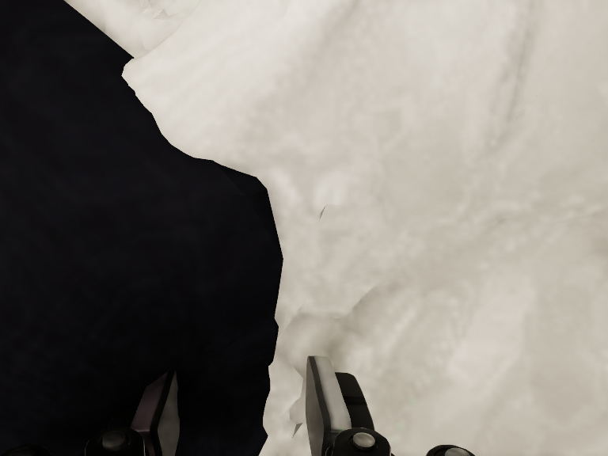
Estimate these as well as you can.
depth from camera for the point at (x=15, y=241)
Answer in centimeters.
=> 11 centimetres
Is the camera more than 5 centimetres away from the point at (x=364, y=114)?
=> Yes
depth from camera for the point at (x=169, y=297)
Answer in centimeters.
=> 13 centimetres
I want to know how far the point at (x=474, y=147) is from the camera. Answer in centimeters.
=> 14 centimetres
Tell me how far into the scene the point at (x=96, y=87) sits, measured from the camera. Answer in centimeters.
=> 12 centimetres
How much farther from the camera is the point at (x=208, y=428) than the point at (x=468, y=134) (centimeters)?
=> 3 centimetres
